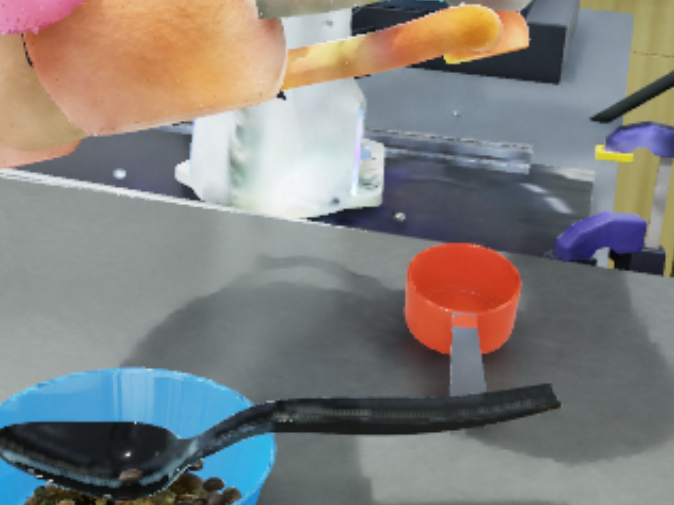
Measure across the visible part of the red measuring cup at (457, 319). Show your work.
Physical size: about 5.8 cm
Opposite edges: (405, 319), (513, 319)
Size in pixels = 513 - 405 = 108 px
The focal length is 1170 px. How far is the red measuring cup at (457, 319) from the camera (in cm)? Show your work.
Distance from the camera = focal length * physical size / size in pixels = 1170 * 5.8 / 108 = 62.8 cm
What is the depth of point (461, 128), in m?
1.29
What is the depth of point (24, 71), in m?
0.34
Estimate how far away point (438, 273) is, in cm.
66.8
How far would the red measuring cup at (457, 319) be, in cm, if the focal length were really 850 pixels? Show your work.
Distance from the camera = focal length * physical size / size in pixels = 850 * 5.8 / 108 = 45.6 cm
